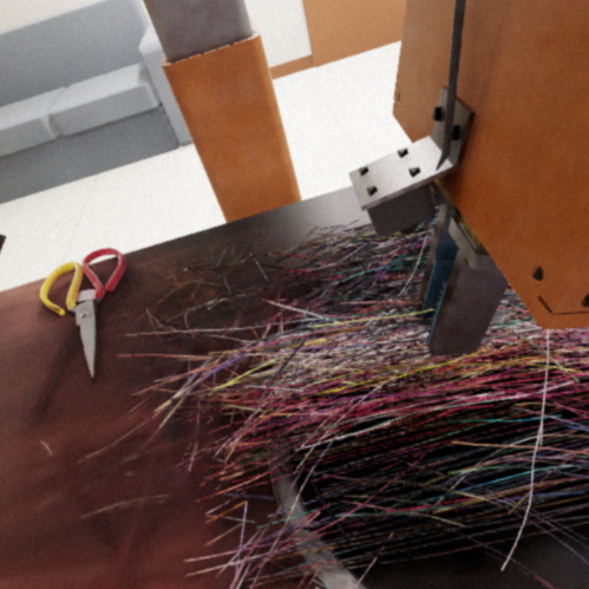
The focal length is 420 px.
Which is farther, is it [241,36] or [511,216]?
[241,36]

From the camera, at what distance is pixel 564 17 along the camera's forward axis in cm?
9.3

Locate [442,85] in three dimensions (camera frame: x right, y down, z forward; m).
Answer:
(0.054, -0.076, 0.158)

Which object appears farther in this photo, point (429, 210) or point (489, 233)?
point (429, 210)

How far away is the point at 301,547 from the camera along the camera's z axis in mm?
248

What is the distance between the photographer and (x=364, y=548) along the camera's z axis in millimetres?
249

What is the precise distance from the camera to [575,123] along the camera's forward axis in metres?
0.09

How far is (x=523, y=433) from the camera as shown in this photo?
0.28 m

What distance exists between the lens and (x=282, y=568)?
0.25 metres

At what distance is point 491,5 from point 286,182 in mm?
601

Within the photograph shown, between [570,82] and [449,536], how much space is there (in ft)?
0.81

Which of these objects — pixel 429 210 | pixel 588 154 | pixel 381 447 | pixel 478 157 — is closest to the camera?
pixel 588 154

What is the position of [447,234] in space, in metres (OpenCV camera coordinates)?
(0.069, -0.027, 0.191)

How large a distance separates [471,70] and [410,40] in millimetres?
68

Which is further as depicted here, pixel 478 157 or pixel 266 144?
pixel 266 144

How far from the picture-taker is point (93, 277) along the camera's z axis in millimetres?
527

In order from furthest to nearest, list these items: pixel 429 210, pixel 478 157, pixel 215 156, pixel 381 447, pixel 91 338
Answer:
1. pixel 215 156
2. pixel 91 338
3. pixel 381 447
4. pixel 429 210
5. pixel 478 157

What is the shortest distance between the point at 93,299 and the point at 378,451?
38.1 centimetres

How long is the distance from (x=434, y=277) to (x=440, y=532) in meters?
0.16

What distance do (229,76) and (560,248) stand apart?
1.955 feet

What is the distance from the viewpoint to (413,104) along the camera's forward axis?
189 mm

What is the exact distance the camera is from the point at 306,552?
0.24 metres

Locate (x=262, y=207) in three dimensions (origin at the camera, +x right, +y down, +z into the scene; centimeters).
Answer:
(-5.6, -14.9, 73.1)
